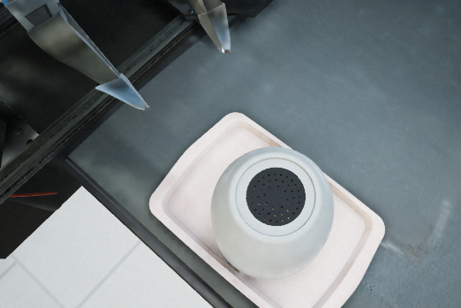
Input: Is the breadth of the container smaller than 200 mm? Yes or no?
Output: yes
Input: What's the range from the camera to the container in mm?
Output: 289 mm
